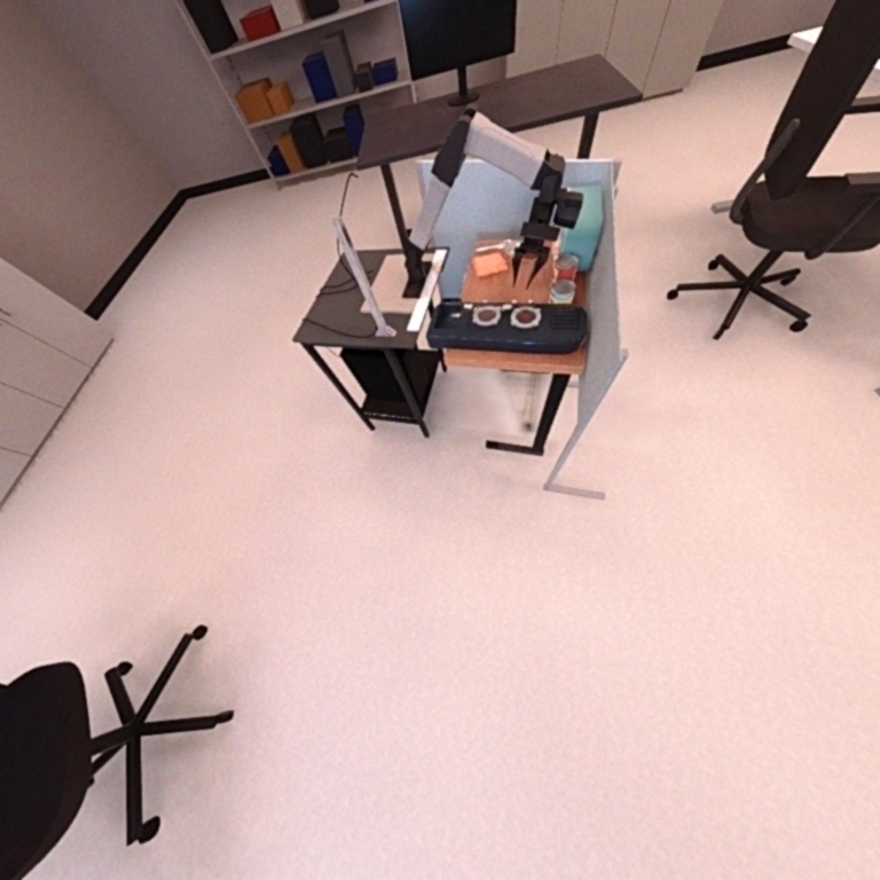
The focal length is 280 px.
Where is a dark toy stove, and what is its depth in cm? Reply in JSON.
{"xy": [449, 321], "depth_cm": 90.2}
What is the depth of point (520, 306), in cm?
84.2
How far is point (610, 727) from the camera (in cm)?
95.3
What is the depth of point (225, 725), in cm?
113.2
